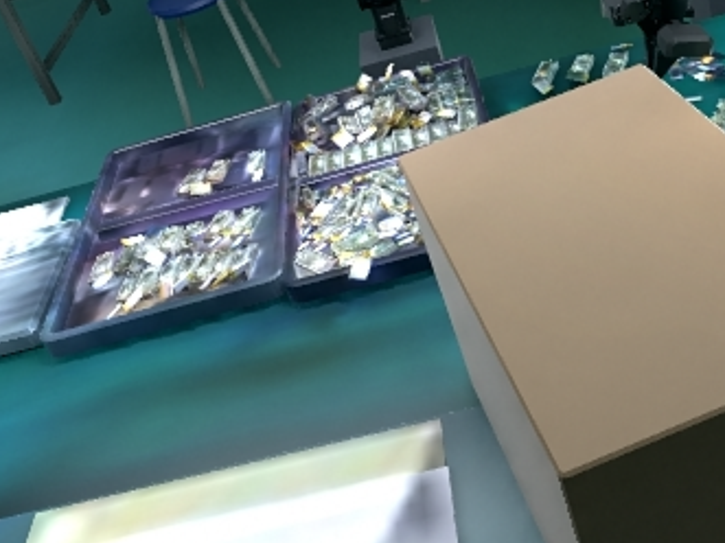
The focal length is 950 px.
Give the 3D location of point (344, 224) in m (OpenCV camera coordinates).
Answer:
(-0.022, -0.064, 1.244)

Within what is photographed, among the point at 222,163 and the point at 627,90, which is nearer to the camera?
the point at 627,90

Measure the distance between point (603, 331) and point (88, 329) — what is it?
793 mm

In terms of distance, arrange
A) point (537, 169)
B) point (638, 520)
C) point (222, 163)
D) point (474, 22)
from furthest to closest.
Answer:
point (474, 22) → point (222, 163) → point (537, 169) → point (638, 520)

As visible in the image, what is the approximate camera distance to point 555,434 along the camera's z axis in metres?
0.55

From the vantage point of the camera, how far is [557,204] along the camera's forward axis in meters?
0.71

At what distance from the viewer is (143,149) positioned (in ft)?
5.19

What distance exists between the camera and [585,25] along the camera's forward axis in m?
2.89

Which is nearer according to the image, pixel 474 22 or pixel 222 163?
pixel 222 163

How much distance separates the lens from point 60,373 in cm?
122.7

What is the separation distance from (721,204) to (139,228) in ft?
3.09

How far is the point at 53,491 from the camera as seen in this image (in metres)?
1.07

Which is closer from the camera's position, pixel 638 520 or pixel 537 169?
pixel 638 520

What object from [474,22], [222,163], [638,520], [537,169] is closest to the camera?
[638,520]

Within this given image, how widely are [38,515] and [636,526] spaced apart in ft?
2.27

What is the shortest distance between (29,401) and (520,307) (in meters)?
0.77

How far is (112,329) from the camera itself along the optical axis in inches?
48.07

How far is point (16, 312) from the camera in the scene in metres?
1.30

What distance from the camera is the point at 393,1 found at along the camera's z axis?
1605 millimetres

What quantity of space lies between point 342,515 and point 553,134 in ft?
1.32

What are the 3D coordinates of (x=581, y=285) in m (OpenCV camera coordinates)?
(0.146, 0.008, 0.634)

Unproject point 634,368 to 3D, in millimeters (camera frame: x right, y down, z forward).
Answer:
(160, 56, 568)

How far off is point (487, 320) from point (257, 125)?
0.98 m
